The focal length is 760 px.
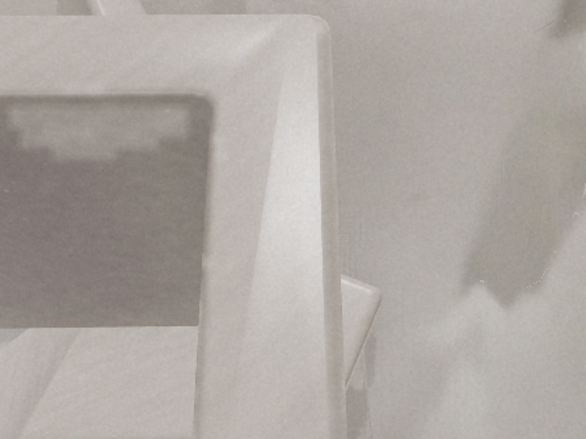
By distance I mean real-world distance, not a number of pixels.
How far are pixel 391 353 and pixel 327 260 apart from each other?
0.177 meters

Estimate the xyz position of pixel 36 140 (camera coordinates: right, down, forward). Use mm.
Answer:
(-40, -12, 120)

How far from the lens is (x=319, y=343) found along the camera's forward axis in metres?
0.091

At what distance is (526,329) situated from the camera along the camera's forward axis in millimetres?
257

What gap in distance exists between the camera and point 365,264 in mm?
269

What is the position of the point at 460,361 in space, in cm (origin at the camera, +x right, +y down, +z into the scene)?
(6.1, 5.2, 27.3)

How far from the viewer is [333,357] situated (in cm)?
9.1

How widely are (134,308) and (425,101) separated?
0.132m

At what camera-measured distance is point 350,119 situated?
10.40 inches

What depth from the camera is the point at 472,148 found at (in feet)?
0.872

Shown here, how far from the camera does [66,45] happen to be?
11.6cm

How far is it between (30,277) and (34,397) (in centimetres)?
10.0

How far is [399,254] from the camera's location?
273mm

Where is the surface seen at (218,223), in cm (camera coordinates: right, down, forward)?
(-1.0, 0.1, 10.0)

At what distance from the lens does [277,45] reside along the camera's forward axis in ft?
0.380
